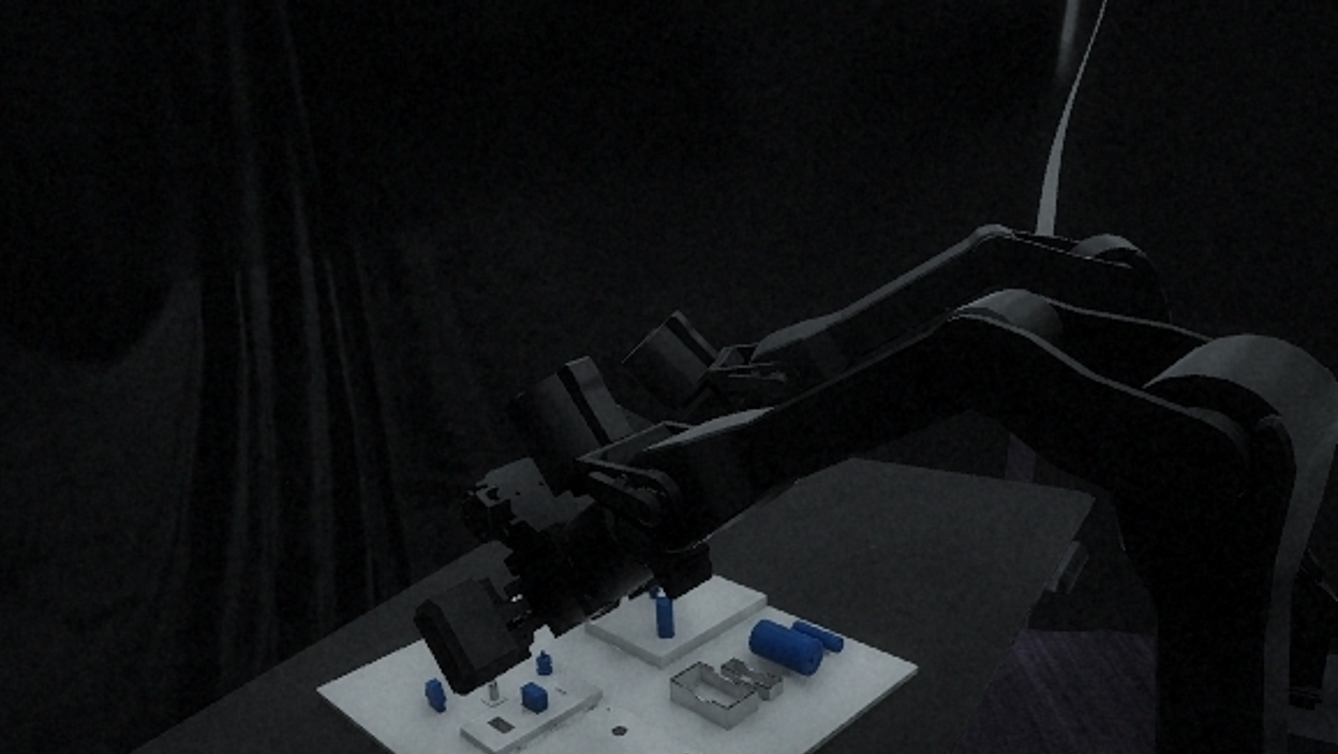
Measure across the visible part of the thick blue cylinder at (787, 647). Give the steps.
Physical span ~ 6.4 cm
Opposite edges: (751, 633), (820, 661)
Span in the image = sqrt((820 - 751)**2 + (661 - 633)**2) = 74 px
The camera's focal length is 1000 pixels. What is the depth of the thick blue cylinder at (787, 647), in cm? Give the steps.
Depth = focal length * physical span / span in the image = 1000 * 6.4 / 74 = 86.5 cm
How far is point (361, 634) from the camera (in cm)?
102.3
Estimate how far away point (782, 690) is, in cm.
85.2
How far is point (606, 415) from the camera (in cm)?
57.0
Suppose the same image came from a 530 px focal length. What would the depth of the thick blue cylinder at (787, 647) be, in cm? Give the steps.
Depth = focal length * physical span / span in the image = 530 * 6.4 / 74 = 45.8 cm
